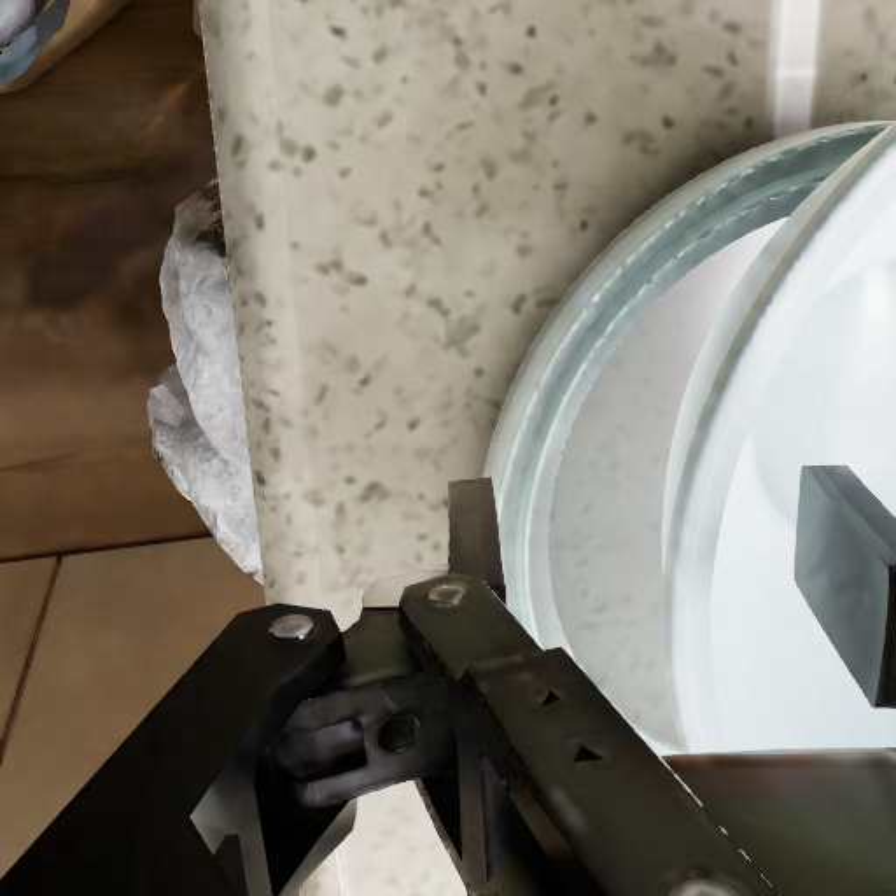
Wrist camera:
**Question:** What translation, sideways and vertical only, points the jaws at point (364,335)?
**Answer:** left: 5.0 centimeters, up: 1.6 centimeters

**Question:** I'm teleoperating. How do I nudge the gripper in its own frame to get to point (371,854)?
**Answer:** left: 5.2 centimeters, down: 12.0 centimeters, forward: 5.1 centimeters

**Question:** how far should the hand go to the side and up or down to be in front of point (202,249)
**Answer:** left: 10.1 centimeters, up: 2.1 centimeters

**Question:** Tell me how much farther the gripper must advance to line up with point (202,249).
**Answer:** 12.8 centimeters

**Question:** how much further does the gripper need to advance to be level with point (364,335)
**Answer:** 5.7 centimeters

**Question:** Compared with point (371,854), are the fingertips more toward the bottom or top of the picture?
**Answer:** top

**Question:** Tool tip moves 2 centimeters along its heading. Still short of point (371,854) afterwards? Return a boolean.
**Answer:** true

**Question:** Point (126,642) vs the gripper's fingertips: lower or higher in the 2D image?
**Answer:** lower

